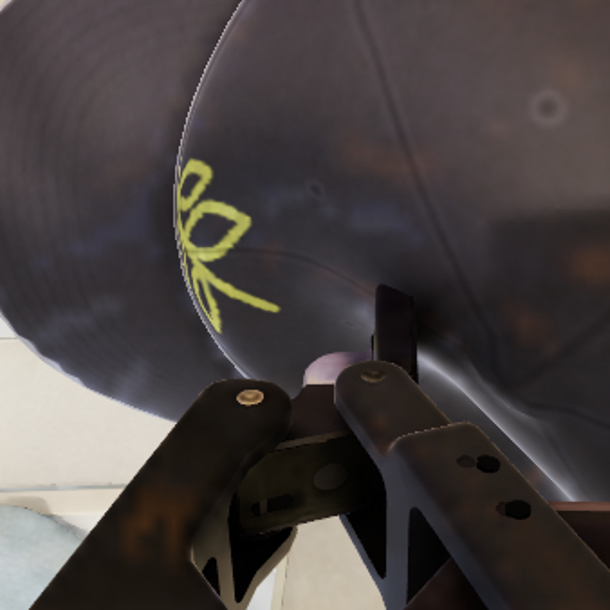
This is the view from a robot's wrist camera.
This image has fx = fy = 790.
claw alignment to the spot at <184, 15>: 84 mm left and 57 mm up.
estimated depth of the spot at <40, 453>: 509 mm.
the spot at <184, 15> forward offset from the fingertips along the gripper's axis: 55 mm.
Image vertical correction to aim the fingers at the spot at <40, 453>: Down.
